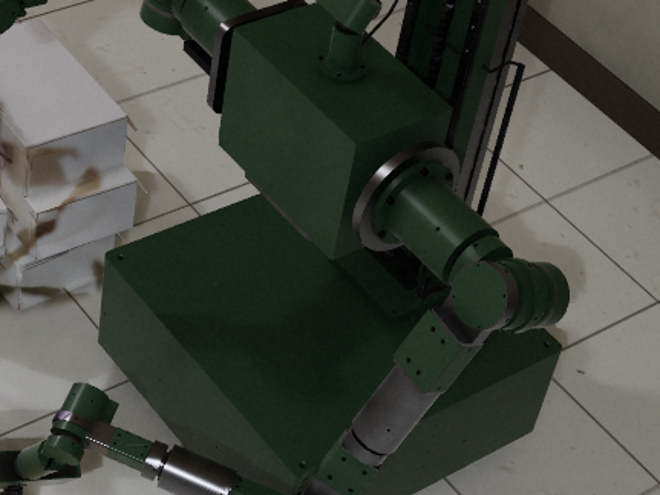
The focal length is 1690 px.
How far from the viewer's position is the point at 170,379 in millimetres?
2528

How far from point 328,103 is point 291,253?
0.522m

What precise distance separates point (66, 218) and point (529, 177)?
980 mm

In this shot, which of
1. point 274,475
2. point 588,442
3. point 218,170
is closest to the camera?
point 274,475

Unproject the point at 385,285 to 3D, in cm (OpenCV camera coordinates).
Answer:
(8.5, 5.9, 259.7)

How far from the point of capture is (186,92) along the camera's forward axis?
328.6cm

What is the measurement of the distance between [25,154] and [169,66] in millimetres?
762

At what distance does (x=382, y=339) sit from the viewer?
2532 mm

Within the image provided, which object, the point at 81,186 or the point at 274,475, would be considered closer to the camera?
the point at 274,475

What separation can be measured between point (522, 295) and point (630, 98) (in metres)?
1.430

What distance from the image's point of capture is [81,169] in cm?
271.7

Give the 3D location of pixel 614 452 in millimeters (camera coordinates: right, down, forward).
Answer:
(468, 337, 2771)

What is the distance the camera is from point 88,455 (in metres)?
2.597

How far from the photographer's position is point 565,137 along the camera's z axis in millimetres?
3370

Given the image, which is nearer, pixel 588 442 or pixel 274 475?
pixel 274 475

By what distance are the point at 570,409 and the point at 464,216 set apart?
81.5cm

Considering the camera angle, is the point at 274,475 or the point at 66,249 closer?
the point at 274,475

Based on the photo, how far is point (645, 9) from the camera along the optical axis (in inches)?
128.82

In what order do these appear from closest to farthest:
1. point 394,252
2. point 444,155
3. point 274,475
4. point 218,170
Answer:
point 444,155, point 274,475, point 394,252, point 218,170

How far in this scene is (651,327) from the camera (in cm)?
300.5

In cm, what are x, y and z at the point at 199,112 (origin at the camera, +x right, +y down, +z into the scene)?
(-25.0, -25.9, 324.8)

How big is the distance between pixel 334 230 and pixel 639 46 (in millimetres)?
1313

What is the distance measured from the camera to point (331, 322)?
100.07 inches
